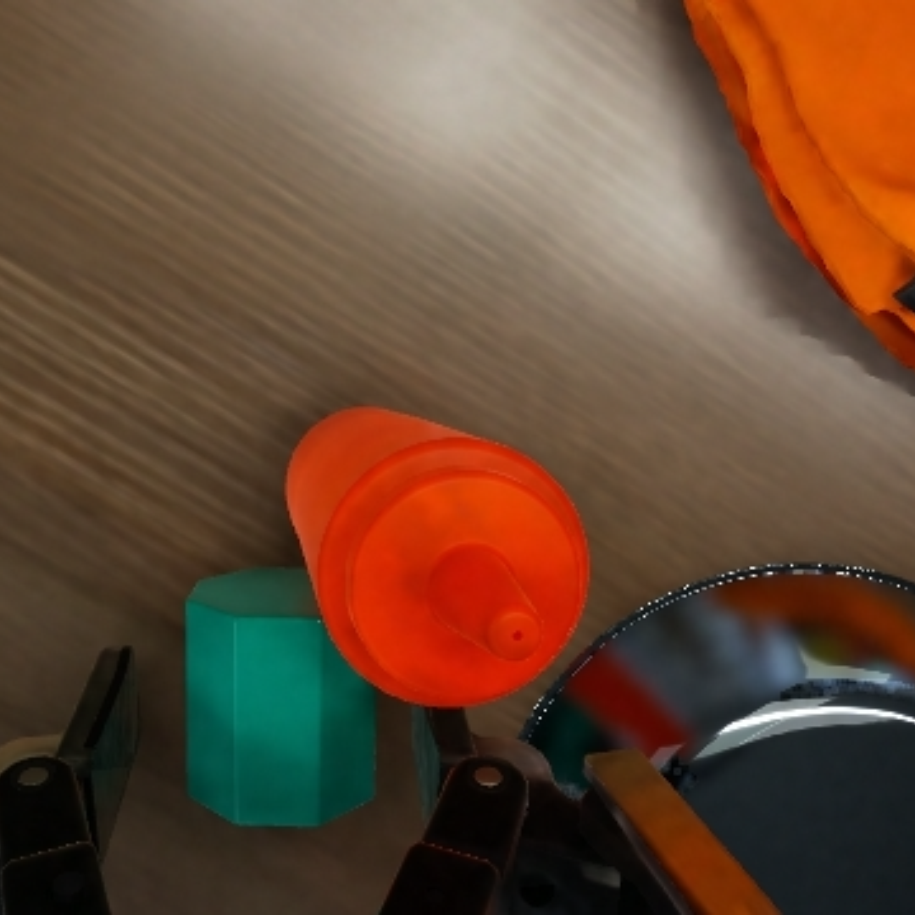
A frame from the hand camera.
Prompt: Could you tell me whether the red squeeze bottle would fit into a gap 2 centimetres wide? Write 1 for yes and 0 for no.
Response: 0

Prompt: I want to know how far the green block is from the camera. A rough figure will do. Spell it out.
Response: seventeen centimetres

